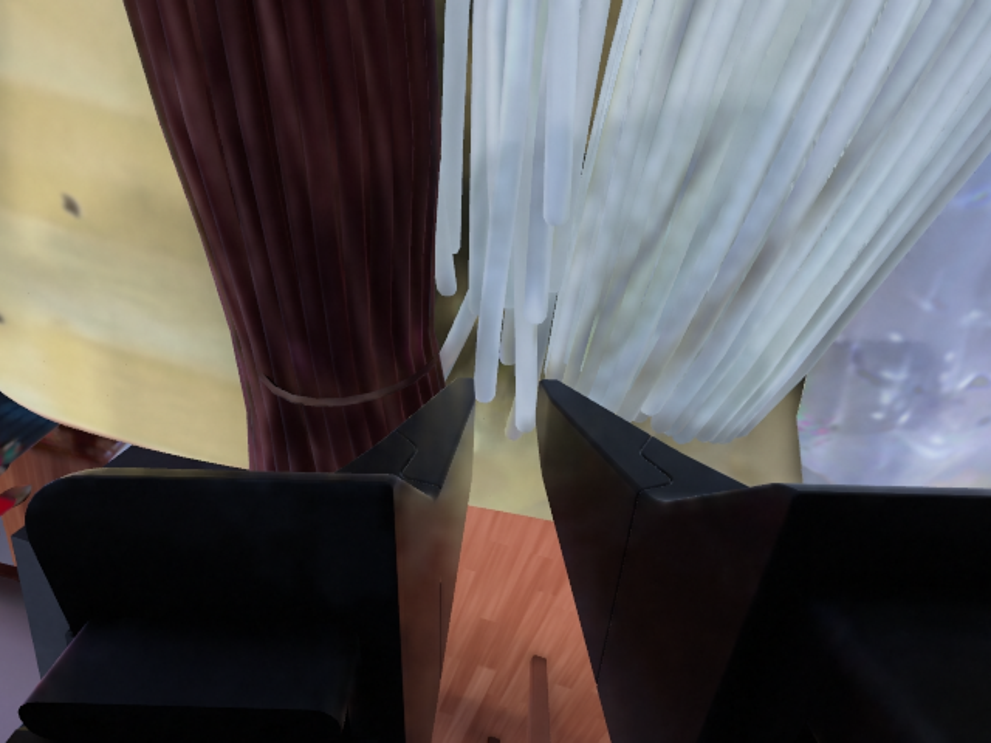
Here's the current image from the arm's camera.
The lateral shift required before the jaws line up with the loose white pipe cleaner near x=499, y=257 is 1 millimeter left.
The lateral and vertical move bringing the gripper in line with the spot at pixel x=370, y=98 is 27 millimeters left and 61 millimeters up.
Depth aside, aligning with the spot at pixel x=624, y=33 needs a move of 22 millimeters right and 73 millimeters up.
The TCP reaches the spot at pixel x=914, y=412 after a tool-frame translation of 120 millimeters right, 17 millimeters down and 26 millimeters forward.
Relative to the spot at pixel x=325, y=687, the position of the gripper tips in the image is higher.
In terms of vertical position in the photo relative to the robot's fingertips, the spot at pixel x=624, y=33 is further up.
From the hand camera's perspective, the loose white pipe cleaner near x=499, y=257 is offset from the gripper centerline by 28 millimeters up.
